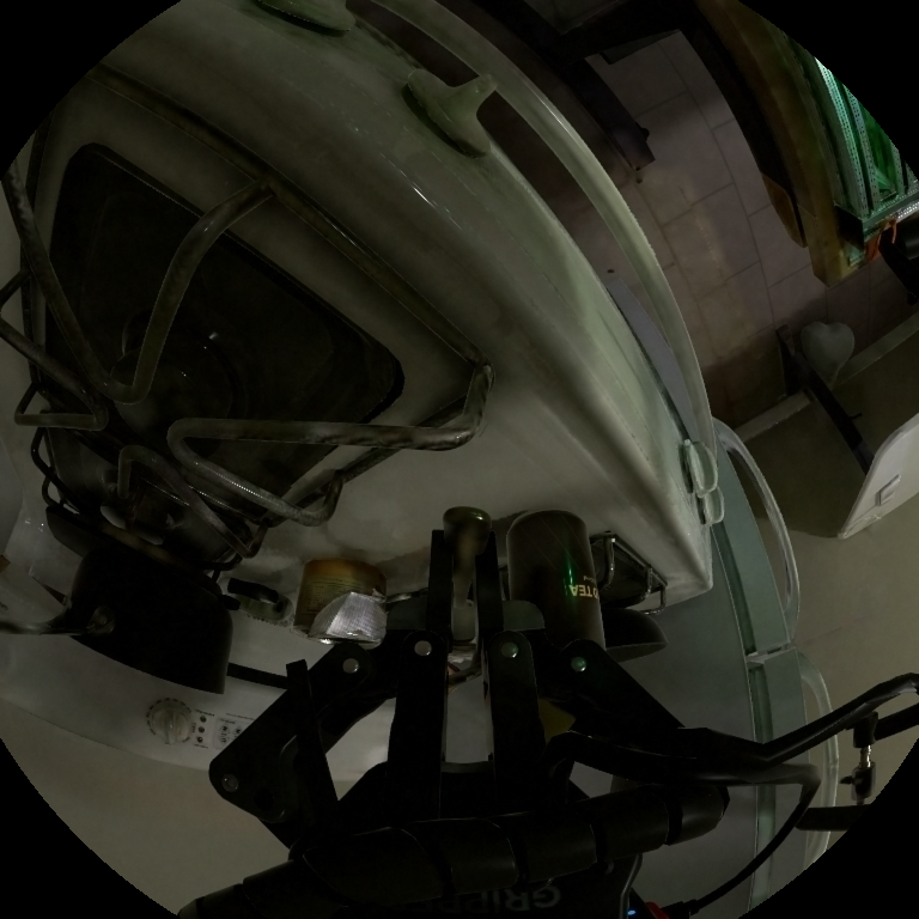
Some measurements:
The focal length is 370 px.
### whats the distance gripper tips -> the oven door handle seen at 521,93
24.1 centimeters

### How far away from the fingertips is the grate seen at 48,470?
31.1 centimeters

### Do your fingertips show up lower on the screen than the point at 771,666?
no

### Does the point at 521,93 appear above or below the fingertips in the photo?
above

